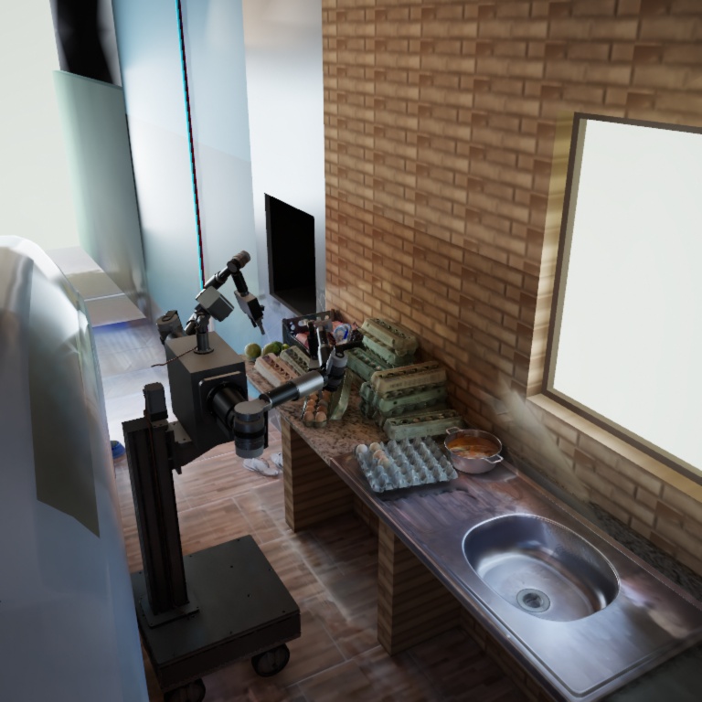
| lens-to-green egg carton at (342, 400) distance (metres) | 2.7 |
| the beige egg carton at (277, 377) z distance from camera (metres) | 3.0 |
| farther from camera (the surface at (70, 358) vs the surface at (509, 271)) | surface at (70, 358) |
| the gray egg tray at (420, 457) depth estimate (metres) | 2.5 |
